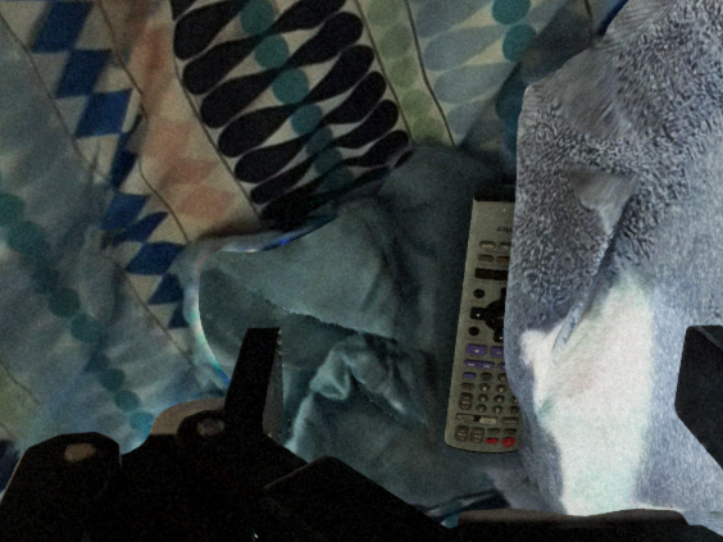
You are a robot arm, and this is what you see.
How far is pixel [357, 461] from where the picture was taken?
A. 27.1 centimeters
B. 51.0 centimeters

B.

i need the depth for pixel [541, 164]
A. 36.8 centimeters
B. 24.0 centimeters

A.

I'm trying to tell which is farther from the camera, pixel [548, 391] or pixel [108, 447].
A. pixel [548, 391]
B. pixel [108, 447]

A.

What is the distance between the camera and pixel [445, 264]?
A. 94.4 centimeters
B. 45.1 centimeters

B.

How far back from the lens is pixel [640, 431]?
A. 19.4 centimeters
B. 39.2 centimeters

B.

